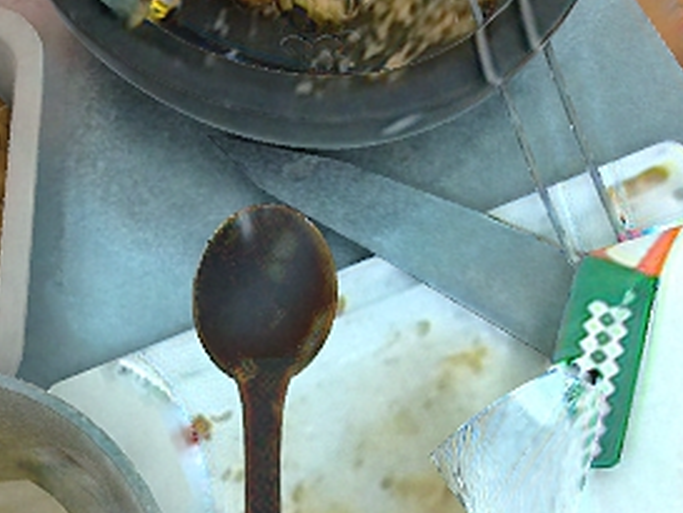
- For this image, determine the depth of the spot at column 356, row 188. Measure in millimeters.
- ~396 millimeters
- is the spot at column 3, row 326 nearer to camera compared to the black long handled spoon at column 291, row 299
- Nope
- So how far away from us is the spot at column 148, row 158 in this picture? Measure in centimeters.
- ~40.7 centimeters
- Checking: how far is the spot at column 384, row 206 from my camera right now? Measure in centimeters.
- ~39.3 centimeters
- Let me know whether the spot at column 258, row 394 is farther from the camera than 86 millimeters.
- Yep
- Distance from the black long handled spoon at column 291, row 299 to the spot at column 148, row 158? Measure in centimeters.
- ~22.5 centimeters
